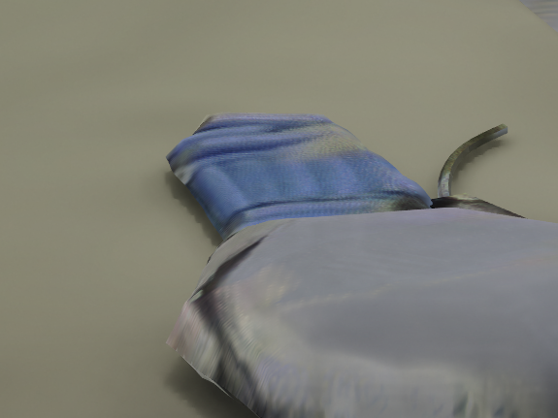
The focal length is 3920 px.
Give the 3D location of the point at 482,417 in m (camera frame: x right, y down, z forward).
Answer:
(0.066, 0.068, 1.272)

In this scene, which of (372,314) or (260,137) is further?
(260,137)

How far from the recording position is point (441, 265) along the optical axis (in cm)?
133.7

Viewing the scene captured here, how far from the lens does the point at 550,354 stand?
1.279m

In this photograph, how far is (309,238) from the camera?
4.497 feet

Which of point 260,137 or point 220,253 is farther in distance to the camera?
point 260,137

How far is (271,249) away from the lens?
4.482 ft

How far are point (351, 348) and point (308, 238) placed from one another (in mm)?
95

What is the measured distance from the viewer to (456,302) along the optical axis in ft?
4.275

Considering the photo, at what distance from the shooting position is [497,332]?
1.287 m

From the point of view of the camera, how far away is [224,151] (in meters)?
1.592

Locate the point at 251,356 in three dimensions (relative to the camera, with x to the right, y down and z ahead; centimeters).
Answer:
(-0.9, 4.9, 130.1)

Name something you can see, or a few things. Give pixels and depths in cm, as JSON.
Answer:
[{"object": "light grey octagonal slab", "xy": [516, 311], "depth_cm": 129.7}]

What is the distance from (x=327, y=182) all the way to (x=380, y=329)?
264 millimetres

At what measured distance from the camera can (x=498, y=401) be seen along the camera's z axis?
127.2 centimetres

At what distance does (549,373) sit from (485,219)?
0.424 feet

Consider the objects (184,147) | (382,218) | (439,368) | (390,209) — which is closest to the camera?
(439,368)

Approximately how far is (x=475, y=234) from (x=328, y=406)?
12.3 cm
